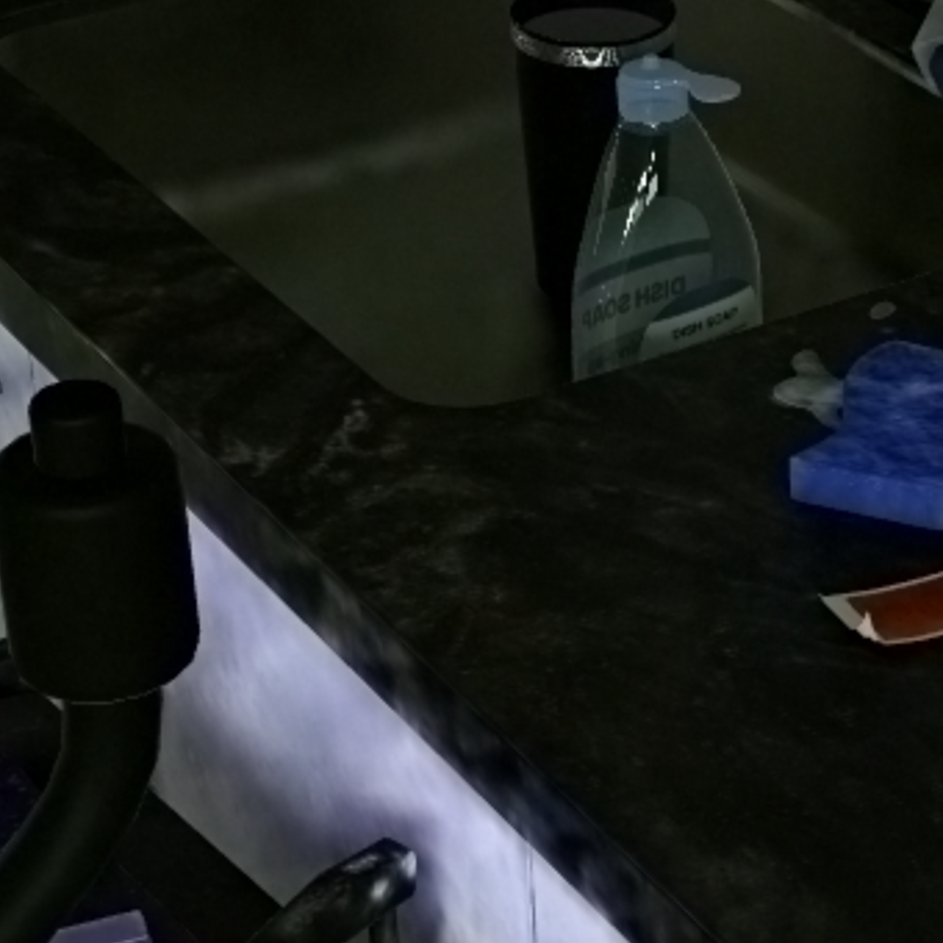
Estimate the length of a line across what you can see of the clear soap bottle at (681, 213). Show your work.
Physical size ~ 7.5 cm
Edges: (585, 218), (746, 211)
Size in the image = sqrt((746 - 585)**2 + (218 - 211)**2) = 161 px
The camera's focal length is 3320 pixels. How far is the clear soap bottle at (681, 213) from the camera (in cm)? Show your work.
Distance = focal length * physical size / size in the image = 3320 * 7.5 / 161 = 154.7 cm
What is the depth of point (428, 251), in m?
1.852
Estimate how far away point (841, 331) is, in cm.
145.7
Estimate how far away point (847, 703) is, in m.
1.202
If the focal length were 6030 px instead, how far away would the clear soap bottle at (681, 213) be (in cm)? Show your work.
Distance = focal length * physical size / size in the image = 6030 * 7.5 / 161 = 280.9 cm
